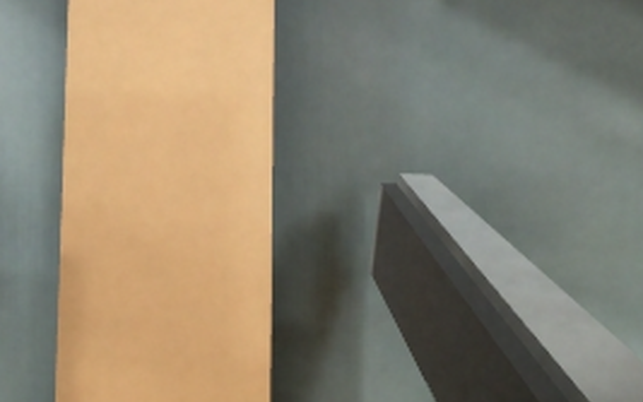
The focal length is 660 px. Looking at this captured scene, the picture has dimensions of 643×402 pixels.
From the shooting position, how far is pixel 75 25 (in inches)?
3.01

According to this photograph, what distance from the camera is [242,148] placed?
0.08m

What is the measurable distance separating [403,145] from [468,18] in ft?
0.08

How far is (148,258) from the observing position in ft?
0.25

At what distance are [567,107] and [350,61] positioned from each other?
3.6 centimetres

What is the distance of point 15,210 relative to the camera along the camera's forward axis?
9.9 cm

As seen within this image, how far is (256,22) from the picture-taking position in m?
0.08

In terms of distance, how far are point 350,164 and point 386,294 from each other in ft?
0.11

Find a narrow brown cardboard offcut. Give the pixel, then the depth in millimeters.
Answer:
(131, 102), 78 millimeters

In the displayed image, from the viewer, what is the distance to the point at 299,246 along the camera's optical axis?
10.7 cm

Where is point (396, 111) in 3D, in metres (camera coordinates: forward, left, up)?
(0.111, -0.011, 0.015)

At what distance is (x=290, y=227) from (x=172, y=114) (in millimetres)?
35

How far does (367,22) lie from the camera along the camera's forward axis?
0.362 feet

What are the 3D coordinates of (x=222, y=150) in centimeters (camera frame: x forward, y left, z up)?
(8.0, 1.3, 0.6)

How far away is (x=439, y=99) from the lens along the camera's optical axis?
112 mm
